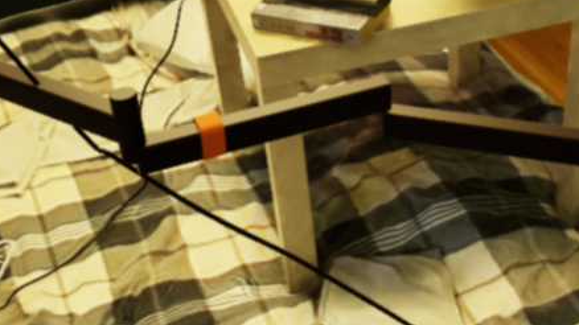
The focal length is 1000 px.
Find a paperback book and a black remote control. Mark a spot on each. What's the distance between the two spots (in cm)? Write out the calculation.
Paperback book: at (329, 31), depth: about 134.8 cm
Black remote control: at (374, 4), depth: about 133.3 cm
Difference in the image plane: about 6.8 cm
Depth difference = 134.8 - 133.3 = 1.5 cm
Total distance = sqrt(difference in the image plane^2 + depth difference^2) = sqrt(6.8^2 + 1.5^2) = 7.0 cm
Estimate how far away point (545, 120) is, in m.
1.862
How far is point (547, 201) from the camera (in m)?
1.731
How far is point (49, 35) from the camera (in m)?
2.125
